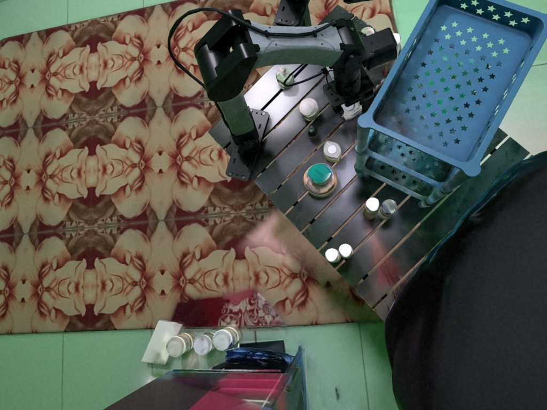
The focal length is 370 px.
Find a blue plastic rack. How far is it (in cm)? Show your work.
Position in the image: (482, 110)
Endpoints: (392, 66), (502, 120)
Size in the image = √((502 − 392)² + (120 − 66)²) = 123 px
Physical size ≈ 18.7 cm
Distance from the camera = focal length × physical size ÷ size in the image = 370 × 18.7 ÷ 123 = 56.3 cm
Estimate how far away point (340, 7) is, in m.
1.047
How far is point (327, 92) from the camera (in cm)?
86.7
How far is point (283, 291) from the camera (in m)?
1.453
